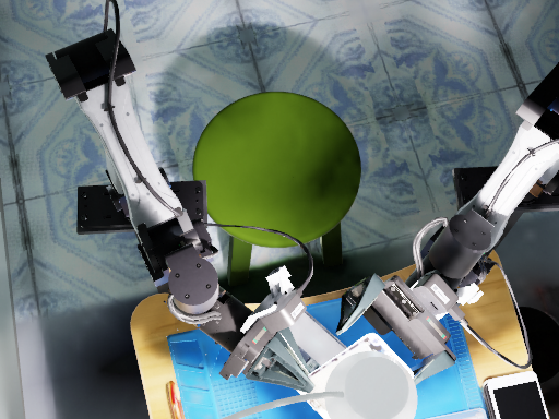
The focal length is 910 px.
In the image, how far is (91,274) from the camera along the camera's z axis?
1920 millimetres

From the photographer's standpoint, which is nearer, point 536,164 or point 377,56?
point 536,164

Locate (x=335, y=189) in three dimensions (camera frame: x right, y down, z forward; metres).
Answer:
(0.102, -0.036, 1.649)

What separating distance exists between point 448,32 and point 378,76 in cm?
21.1

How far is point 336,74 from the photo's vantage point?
2.113 m

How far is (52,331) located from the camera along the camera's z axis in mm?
1872

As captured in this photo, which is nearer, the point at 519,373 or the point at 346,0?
the point at 519,373

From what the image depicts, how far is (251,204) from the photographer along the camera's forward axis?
163.5 centimetres

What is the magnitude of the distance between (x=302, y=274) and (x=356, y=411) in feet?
3.556

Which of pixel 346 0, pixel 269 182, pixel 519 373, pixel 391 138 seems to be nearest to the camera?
pixel 519 373

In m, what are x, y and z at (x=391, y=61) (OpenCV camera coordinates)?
(0.261, -0.345, 2.128)

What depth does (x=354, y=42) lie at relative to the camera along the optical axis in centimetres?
214.8

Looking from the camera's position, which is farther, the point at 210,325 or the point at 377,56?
the point at 377,56

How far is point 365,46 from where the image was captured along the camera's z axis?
84.40 inches

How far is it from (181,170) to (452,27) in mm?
731

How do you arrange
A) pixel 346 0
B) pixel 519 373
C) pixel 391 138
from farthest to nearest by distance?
pixel 346 0 → pixel 391 138 → pixel 519 373

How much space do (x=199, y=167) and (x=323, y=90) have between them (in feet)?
1.774

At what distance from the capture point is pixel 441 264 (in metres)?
1.124

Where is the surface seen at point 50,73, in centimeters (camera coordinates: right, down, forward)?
(-52.9, -31.4, 211.0)

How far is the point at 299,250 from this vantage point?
1.944 m

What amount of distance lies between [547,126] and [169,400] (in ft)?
2.238

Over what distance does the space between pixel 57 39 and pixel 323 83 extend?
2.084 ft

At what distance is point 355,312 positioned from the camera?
1060mm
